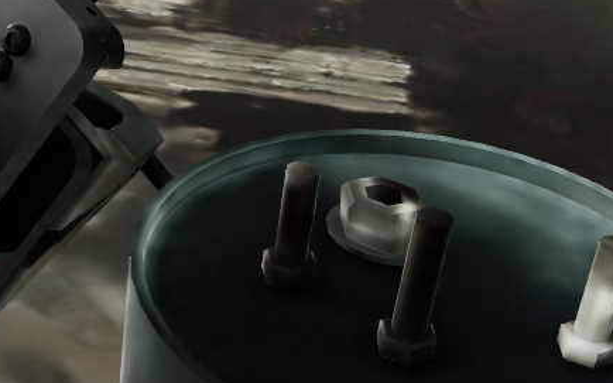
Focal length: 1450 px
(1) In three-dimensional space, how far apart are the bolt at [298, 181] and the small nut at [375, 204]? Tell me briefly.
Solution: Best guess: 2.2 cm.
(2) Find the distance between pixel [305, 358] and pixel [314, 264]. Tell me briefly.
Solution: They're about 1.9 cm apart.
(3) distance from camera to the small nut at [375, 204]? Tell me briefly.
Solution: 23.9 cm, roughly.
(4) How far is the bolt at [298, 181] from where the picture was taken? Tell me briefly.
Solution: Looks like 22.1 cm.
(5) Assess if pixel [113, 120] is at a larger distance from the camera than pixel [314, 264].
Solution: yes
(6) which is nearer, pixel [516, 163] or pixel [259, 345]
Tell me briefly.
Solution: Pixel [259, 345], it seems.
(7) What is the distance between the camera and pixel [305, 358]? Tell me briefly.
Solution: 21.6 cm, roughly.
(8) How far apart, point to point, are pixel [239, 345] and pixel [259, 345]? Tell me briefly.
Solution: Around 0.3 cm, point to point.
